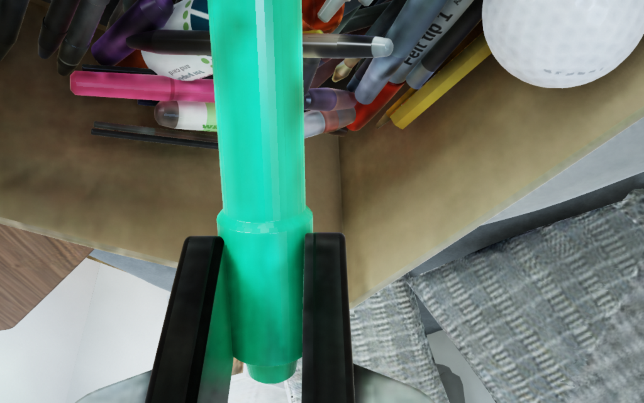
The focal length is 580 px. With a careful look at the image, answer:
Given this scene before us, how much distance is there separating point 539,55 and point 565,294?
39.82 inches

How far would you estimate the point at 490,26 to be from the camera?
0.155 m

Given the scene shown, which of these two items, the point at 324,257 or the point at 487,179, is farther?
the point at 487,179

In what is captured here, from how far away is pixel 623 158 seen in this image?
2.091ft

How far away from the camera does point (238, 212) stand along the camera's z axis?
91mm

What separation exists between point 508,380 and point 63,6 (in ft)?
3.727

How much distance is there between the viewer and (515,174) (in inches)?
7.28

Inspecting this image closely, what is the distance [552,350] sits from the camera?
1.080 metres

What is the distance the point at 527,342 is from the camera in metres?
1.098

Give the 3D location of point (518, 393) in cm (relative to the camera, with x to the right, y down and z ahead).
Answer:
(38.6, 37.6, 113.2)

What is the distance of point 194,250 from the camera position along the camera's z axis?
91 mm

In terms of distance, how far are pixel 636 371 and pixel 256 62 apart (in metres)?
1.177

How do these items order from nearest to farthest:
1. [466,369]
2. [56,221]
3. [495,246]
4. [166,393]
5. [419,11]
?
[166,393]
[419,11]
[56,221]
[495,246]
[466,369]

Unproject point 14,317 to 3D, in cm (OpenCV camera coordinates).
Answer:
(-28.2, 10.6, 52.8)

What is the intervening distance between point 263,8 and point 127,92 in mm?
137

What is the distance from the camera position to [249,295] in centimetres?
9.4

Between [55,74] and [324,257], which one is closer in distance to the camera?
[324,257]
